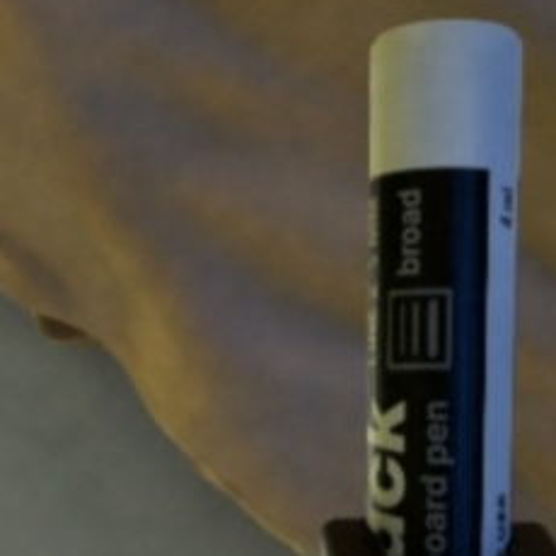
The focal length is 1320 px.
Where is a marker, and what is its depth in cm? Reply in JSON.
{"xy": [426, 305], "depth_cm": 15.5}
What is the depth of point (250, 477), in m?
0.297
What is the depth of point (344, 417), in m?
0.282
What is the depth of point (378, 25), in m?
0.222
